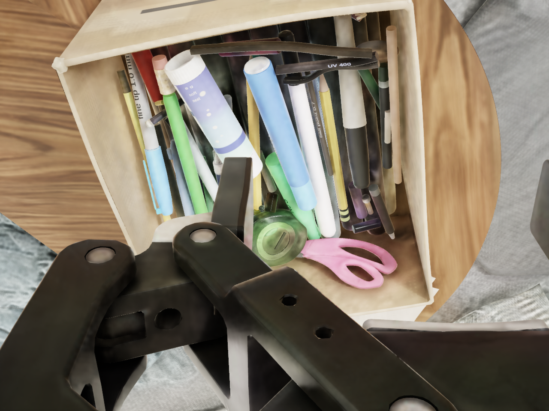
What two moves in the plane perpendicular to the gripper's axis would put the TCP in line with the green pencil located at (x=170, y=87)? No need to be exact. Aligning the claw with the green pencil located at (x=170, y=87) in the gripper's frame takes 4 in left and 2 in down.
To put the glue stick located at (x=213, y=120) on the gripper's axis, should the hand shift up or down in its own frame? In the tool frame, the vertical direction toward the glue stick located at (x=213, y=120) is down.
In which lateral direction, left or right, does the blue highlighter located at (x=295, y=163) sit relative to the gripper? To center on the blue highlighter located at (x=295, y=163), the arm must translate left.
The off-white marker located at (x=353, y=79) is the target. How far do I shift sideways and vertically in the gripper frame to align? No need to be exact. Aligning the claw with the off-white marker located at (x=353, y=79) in gripper coordinates takes 1 in right and 2 in down.
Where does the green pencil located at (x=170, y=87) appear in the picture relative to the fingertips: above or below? In the picture, the green pencil located at (x=170, y=87) is above the fingertips.
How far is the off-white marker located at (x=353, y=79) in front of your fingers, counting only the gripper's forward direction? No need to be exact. The gripper's remaining advance to be level with the off-white marker located at (x=353, y=79) is 10 in.
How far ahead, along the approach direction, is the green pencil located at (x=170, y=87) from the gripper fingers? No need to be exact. Counting only the direction the gripper points, the green pencil located at (x=170, y=87) is ahead of the jaw tips by 9 in.
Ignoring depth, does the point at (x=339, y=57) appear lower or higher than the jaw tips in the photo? In the photo, the point at (x=339, y=57) appears higher than the jaw tips.
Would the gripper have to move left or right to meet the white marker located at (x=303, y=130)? The side of the gripper that the white marker located at (x=303, y=130) is on is the left.
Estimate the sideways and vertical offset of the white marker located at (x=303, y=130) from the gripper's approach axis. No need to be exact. The sideways and vertical offset from the gripper's axis to the white marker located at (x=303, y=130) is 1 in left and 3 in down.
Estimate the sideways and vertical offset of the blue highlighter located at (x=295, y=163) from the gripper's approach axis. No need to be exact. In the end effector's frame, pointing the fingers straight at the blue highlighter located at (x=295, y=163) calls for a shift of 1 in left and 4 in down.
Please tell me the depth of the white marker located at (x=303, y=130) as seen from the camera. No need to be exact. In camera coordinates, the white marker located at (x=303, y=130) has a depth of 17 in.
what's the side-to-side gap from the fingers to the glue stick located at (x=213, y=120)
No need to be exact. The left-right offset of the glue stick located at (x=213, y=120) with respect to the end effector is 3 in left.
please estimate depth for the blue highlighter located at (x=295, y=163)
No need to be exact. Seen from the camera, the blue highlighter located at (x=295, y=163) lies at a depth of 17 in.
